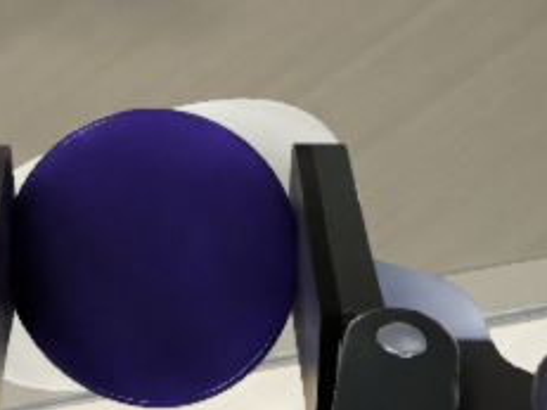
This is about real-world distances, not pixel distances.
straight-line distance the spot at pixel (524, 340) to the spot at pixel (415, 389)	0.396m
the spot at pixel (86, 228) ↔ the spot at pixel (268, 268) distance	0.025m
additional distance the spot at pixel (332, 226) beyond the spot at pixel (415, 389)	0.026m
